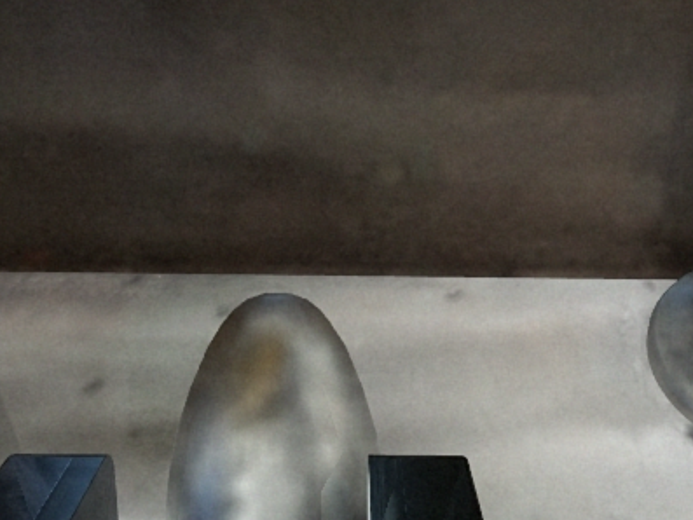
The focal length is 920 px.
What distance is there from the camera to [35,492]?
6.1 centimetres

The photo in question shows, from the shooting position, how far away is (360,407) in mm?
74

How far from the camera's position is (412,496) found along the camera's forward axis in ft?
0.200

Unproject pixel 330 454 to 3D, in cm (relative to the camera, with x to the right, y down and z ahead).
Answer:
(-0.1, 1.5, 7.0)

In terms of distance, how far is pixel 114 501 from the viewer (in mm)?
69

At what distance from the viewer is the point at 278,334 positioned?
73 mm

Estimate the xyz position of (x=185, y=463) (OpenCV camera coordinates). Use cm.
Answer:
(-1.3, 1.6, 7.1)

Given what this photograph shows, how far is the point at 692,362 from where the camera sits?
0.160 meters

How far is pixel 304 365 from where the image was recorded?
2.83 inches

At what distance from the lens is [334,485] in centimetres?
6.9

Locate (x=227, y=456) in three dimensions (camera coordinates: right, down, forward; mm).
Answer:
(-9, 15, 69)

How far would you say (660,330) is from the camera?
6.61 inches
